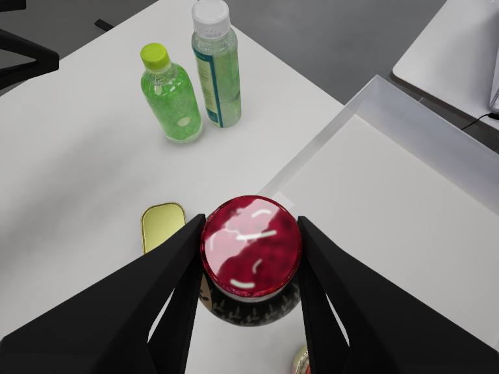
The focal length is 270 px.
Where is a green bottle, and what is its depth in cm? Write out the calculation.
Location: (217, 86)
Edges: (198, 77), (238, 74)
Size in pixels = sqrt((238 - 198)^2 + (77 - 74)^2) = 40 px
True size: about 5.3 cm
Depth = focal length * true size / size in pixels = 270 * 5.3 / 40 = 35.8 cm
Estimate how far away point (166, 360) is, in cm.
8.6
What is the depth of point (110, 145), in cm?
42.8
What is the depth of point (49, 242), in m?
0.371
